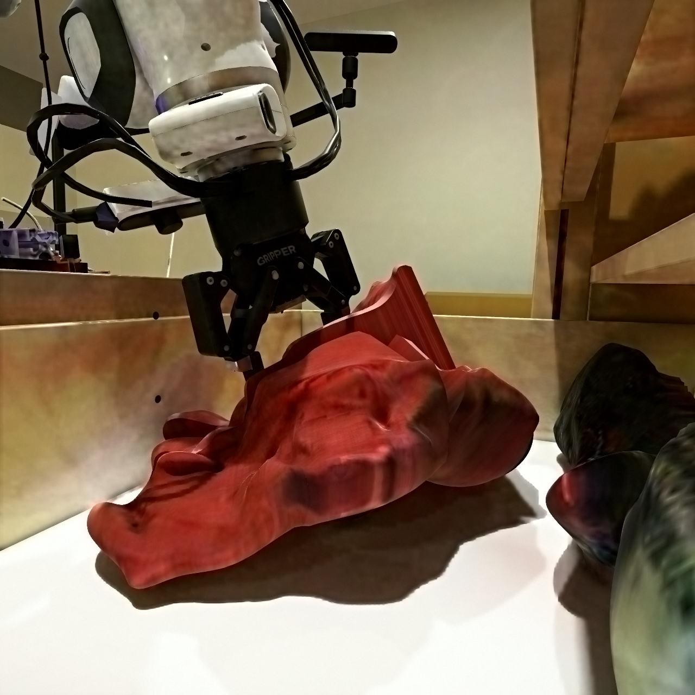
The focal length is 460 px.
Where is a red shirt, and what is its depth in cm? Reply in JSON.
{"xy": [373, 440], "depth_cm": 25.3}
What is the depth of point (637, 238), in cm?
57.0
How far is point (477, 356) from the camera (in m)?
0.568
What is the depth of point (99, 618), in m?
0.240
